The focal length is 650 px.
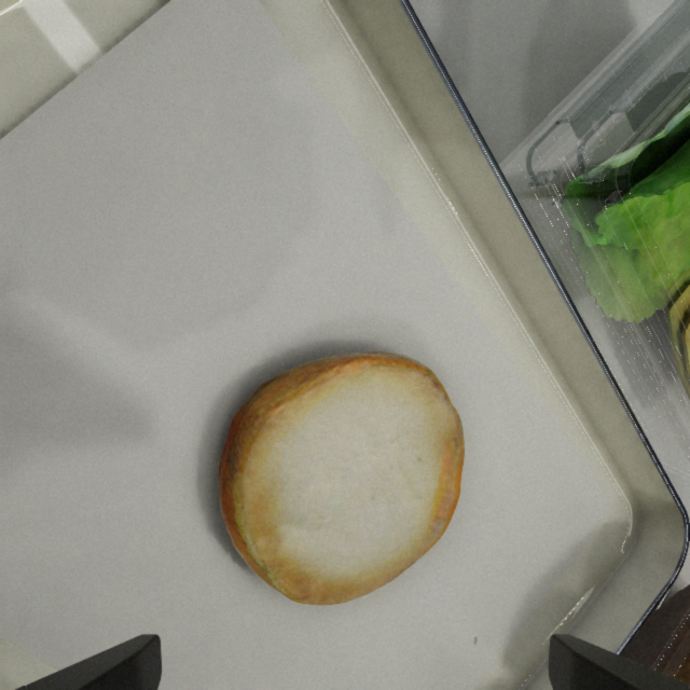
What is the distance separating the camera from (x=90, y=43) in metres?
0.194

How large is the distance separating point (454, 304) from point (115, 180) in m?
0.139

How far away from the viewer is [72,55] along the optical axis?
19.2 cm

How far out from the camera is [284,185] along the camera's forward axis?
227mm

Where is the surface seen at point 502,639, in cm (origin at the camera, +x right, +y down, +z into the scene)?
(7.6, 14.2, 31.3)

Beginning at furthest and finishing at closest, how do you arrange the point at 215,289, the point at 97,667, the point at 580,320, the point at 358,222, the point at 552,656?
the point at 580,320
the point at 358,222
the point at 215,289
the point at 552,656
the point at 97,667

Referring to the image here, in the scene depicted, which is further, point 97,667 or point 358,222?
point 358,222

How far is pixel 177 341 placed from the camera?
8.60 inches

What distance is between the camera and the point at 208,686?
0.801 ft

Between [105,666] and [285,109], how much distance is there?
6.91 inches

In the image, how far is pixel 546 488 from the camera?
0.311 metres

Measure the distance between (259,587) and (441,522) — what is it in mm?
75

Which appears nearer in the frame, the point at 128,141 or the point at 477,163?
the point at 128,141

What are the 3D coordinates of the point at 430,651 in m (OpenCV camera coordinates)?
(0.039, 0.138, 0.293)

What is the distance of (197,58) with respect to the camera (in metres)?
0.206

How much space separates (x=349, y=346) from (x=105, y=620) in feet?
0.421

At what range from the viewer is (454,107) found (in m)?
0.227
